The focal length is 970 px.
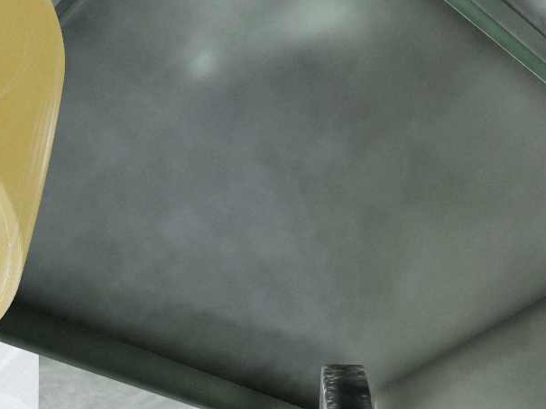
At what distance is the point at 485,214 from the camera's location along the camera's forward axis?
0.36 m

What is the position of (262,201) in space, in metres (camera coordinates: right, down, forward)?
(-0.004, -0.001, 0.340)

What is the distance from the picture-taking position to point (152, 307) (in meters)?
0.39

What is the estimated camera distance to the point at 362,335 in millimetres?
414

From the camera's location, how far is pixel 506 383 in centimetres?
39.8

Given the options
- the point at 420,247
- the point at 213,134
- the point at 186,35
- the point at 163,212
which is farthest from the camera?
the point at 420,247

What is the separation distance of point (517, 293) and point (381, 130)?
0.12m

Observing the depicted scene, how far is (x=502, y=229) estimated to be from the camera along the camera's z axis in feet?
1.19

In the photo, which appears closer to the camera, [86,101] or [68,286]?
[86,101]

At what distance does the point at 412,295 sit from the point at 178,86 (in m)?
0.15

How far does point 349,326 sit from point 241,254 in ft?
0.23

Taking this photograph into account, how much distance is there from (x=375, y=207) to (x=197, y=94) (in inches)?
3.33

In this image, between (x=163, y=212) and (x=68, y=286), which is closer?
(x=163, y=212)

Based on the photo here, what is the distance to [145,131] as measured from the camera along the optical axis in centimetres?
31.0

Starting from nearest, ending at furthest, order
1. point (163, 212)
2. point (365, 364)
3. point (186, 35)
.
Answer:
point (186, 35)
point (163, 212)
point (365, 364)

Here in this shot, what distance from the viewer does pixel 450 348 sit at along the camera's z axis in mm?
428

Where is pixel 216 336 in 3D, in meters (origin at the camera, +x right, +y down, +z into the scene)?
(-0.024, 0.055, 0.405)

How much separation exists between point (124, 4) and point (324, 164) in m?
0.09

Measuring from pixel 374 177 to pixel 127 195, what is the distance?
85mm

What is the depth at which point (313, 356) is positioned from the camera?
0.42 m

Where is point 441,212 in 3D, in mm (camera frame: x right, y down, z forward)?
(62, 3, 353)

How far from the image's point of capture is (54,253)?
1.160 feet
